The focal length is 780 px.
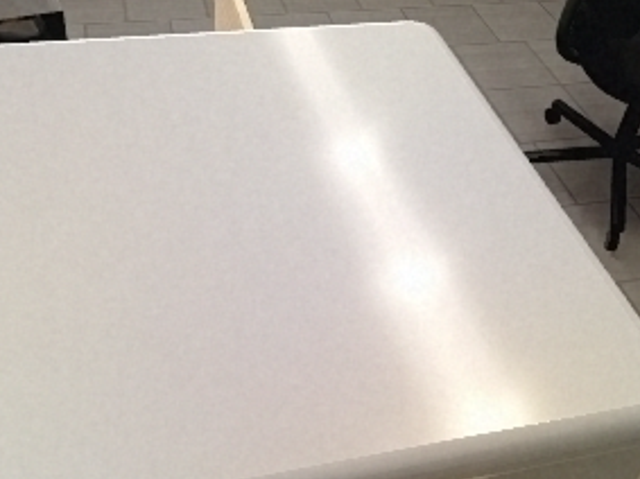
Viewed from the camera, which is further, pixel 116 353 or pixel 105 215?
pixel 105 215

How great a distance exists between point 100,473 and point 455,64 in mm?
146

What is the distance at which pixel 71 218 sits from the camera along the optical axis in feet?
0.527

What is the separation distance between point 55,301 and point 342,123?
8.3cm

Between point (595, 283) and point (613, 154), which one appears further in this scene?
point (613, 154)

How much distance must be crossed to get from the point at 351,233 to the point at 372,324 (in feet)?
0.080

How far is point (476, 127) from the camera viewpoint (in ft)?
0.640

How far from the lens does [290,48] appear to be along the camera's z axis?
0.216 m

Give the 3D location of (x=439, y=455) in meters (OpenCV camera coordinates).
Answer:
(0.019, 0.035, 0.129)

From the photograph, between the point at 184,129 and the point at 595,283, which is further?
the point at 184,129

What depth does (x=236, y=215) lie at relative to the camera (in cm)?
16.5

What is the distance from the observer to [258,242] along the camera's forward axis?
6.29 inches

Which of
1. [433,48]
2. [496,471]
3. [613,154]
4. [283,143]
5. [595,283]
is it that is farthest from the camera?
[613,154]

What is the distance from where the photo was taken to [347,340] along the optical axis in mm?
143

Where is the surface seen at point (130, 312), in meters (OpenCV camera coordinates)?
(-0.035, 0.013, 0.144)

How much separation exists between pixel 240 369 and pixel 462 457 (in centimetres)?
4.0

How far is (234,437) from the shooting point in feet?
0.418

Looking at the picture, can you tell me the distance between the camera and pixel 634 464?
0.502 feet

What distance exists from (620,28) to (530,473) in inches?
73.48

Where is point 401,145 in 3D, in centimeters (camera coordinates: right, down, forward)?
(2.0, -2.3, 18.7)

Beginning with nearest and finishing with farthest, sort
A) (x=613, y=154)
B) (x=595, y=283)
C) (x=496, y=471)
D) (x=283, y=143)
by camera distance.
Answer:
1. (x=496, y=471)
2. (x=595, y=283)
3. (x=283, y=143)
4. (x=613, y=154)

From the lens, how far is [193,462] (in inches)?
4.88

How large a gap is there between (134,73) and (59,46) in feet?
0.080
